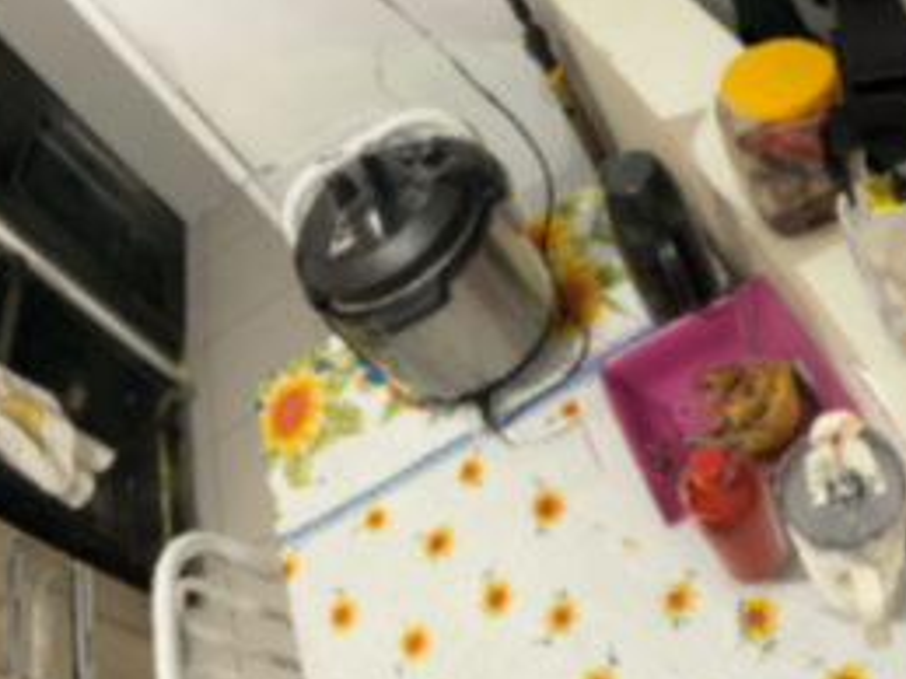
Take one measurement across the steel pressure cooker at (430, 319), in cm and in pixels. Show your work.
Actual size ≈ 27.3 cm
Edges: (365, 363), (535, 249)
Size in the image = √((535 - 365)² + (363 - 249)²) = 205 px
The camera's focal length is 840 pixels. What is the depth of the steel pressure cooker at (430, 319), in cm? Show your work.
Depth = focal length × actual size / size in the image = 840 × 27.3 / 205 = 111.9 cm
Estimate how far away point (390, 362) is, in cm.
107.3
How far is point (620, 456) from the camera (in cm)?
103.0
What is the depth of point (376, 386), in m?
1.248
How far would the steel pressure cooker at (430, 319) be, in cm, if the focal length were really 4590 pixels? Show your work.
Depth = focal length × actual size / size in the image = 4590 × 27.3 / 205 = 611.3 cm
